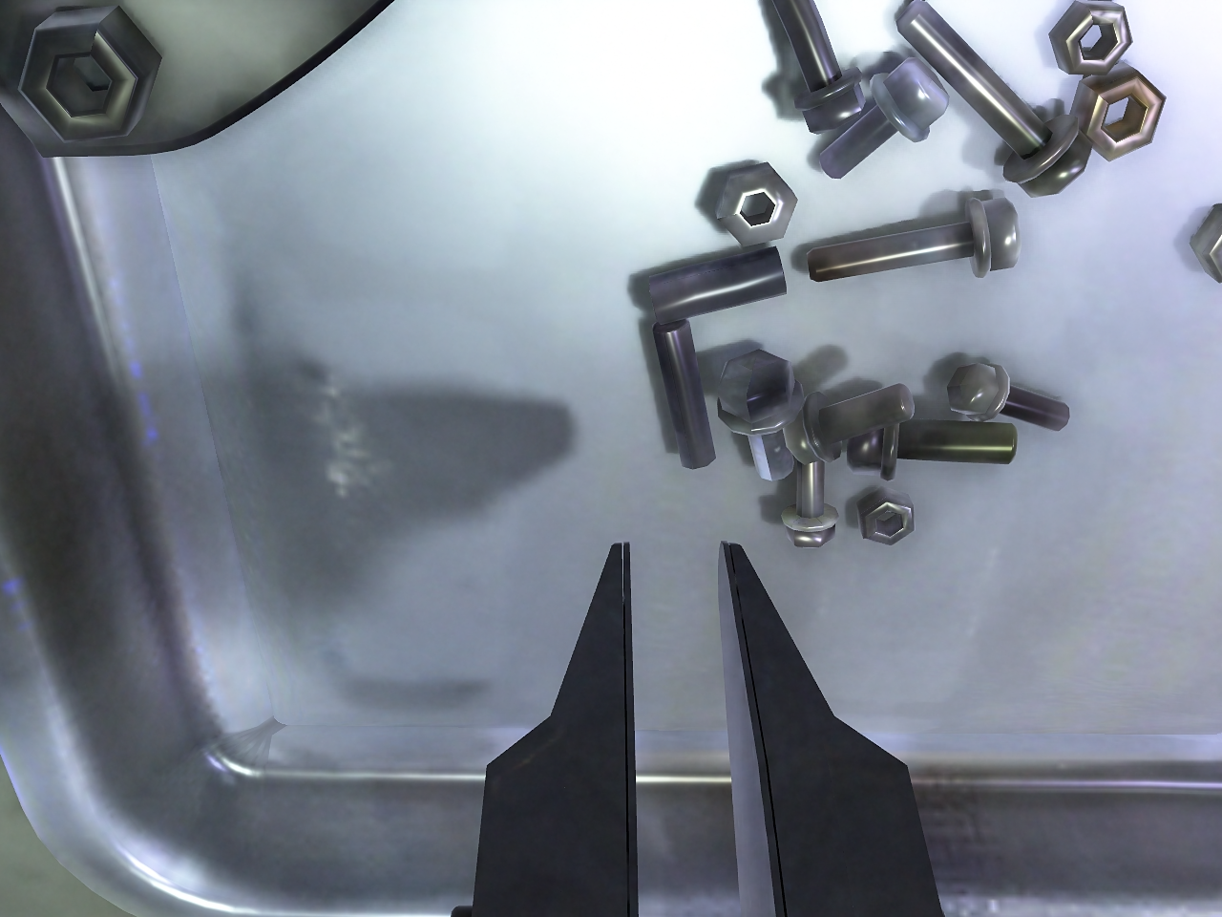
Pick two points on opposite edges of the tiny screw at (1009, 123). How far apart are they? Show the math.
Actual size ≈ 2.1 cm
Opposite edges: (921, 56), (1077, 176)
Size in pixels = √((1077 − 921)² + (176 − 56)²) = 197 px
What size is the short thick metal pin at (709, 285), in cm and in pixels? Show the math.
Actual size ≈ 1.5 cm
Opposite edges: (652, 300), (782, 268)
Size in pixels = √((782 − 652)² + (300 − 268)²) = 134 px
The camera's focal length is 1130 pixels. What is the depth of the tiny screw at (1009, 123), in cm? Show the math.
Distance from the camera = focal length × actual size ÷ size in pixels = 1130 × 2.1 ÷ 197 = 12.0 cm
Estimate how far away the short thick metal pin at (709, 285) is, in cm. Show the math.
Distance from the camera = focal length × actual size ÷ size in pixels = 1130 × 1.5 ÷ 134 = 12.6 cm
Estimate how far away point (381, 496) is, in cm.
15.1
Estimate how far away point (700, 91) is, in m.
0.123
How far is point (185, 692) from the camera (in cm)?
16.9
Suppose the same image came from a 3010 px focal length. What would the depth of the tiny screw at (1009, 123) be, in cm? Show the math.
Distance from the camera = focal length × actual size ÷ size in pixels = 3010 × 2.1 ÷ 197 = 32.1 cm
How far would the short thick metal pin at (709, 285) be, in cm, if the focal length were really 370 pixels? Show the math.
Distance from the camera = focal length × actual size ÷ size in pixels = 370 × 1.5 ÷ 134 = 4.1 cm
